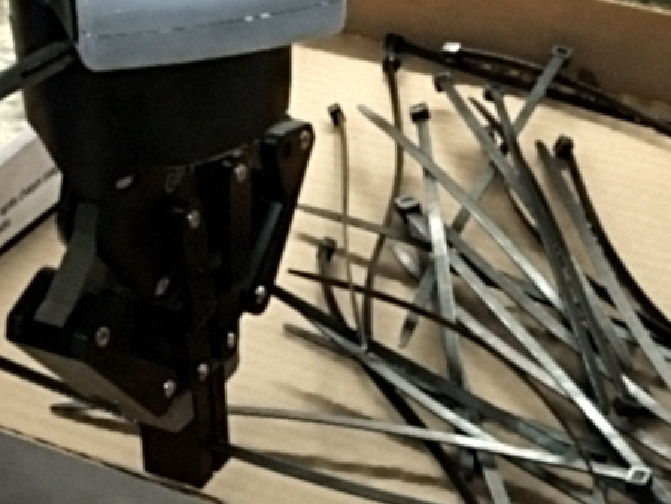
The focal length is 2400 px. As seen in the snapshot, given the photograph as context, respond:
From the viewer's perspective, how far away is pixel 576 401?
0.755 m

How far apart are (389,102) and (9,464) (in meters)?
0.282

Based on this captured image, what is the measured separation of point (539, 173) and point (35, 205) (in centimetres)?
18.6

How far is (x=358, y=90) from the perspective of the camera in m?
0.952

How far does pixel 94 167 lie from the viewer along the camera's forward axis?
2.082 feet

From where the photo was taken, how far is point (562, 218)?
0.867 meters

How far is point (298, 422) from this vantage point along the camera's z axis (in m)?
0.774

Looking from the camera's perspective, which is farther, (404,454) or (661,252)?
(661,252)

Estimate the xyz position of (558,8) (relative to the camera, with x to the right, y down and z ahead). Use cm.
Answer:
(8.7, -9.5, 93.6)

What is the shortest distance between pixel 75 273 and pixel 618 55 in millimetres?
349

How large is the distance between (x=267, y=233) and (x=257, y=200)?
1.3cm

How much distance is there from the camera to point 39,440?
0.704 m

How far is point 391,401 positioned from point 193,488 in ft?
0.238

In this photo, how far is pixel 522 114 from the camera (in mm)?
896

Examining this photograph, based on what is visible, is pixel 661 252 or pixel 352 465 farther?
pixel 661 252

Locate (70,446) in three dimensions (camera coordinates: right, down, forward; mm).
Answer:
(-85, 62, 768)

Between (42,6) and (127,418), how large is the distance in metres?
0.164

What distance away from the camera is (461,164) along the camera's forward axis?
0.901 metres

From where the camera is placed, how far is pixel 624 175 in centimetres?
89.0

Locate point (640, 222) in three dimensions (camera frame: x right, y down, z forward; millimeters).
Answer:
(109, -10, 863)
